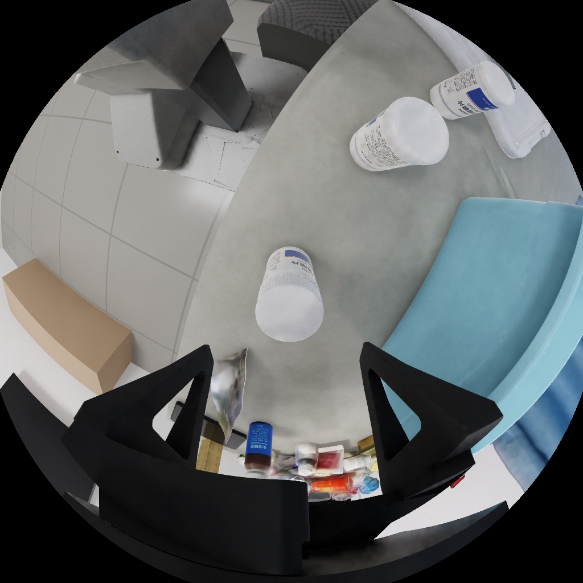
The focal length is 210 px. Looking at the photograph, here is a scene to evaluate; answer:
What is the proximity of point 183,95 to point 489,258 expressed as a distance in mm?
532

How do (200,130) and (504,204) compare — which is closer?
(504,204)

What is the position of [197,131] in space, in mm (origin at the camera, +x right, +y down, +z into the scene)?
(-305, -519, 503)

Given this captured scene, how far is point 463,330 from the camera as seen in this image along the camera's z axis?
136 millimetres

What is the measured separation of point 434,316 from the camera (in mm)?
180

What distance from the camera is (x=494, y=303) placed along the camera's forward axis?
0.360 ft

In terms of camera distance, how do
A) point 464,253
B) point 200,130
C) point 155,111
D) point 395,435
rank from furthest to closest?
point 200,130, point 155,111, point 464,253, point 395,435

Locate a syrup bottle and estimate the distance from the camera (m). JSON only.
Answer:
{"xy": [255, 442], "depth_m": 0.301}

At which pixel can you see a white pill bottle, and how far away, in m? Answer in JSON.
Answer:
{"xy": [298, 265], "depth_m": 0.155}

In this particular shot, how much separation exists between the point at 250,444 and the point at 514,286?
0.412 m

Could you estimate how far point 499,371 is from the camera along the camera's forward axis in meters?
0.086

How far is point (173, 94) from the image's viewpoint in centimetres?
24.5

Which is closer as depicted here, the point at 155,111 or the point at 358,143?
the point at 358,143

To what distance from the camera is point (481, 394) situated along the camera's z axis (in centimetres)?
9.3

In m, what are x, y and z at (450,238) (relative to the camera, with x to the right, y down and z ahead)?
(0.173, -0.057, 0.181)

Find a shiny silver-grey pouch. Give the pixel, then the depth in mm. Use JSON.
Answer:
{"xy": [229, 378], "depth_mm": 260}

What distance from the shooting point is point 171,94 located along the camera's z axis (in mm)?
241

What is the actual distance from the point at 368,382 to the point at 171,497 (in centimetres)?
9.7

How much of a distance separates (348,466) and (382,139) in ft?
1.860

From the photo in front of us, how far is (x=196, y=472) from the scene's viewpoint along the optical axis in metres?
0.030
